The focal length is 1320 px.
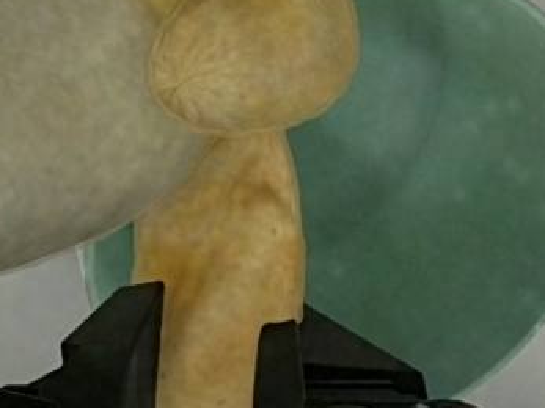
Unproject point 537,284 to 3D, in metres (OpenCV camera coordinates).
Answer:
(0.068, 0.021, 0.342)

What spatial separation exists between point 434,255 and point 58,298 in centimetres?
11.2

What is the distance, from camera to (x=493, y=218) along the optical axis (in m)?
0.36

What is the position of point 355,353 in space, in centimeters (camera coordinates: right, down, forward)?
(1.0, 1.7, 15.2)

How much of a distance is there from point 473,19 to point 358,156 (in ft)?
0.21

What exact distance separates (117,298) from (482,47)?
0.703ft

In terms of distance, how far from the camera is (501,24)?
1.098ft

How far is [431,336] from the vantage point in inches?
14.12

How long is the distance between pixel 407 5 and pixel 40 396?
26.6 cm

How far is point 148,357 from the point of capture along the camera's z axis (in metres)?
0.15

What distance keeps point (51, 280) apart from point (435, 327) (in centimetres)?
11.5

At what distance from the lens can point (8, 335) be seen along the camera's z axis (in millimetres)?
395

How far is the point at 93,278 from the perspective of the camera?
0.953ft

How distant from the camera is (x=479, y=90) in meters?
0.37

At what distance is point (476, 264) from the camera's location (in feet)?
1.19

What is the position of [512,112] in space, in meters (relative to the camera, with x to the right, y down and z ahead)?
(0.064, -0.025, 0.355)

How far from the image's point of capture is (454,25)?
1.208 ft

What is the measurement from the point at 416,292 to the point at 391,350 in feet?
0.07
